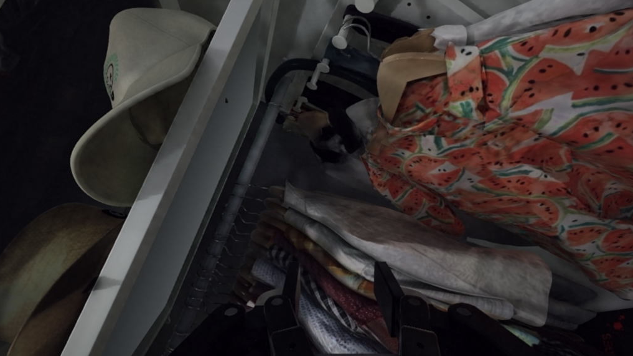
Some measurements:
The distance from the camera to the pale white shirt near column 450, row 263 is 36.0 centimeters.
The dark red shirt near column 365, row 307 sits 33.8 centimeters from the camera.
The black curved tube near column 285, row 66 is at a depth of 47.4 centimeters.
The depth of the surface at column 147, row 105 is 33.0 centimeters.
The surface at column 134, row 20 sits 22.3 centimeters from the camera.
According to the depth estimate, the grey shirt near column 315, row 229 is 43.1 centimeters from the camera.
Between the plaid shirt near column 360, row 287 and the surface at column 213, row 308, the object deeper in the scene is the surface at column 213, row 308.
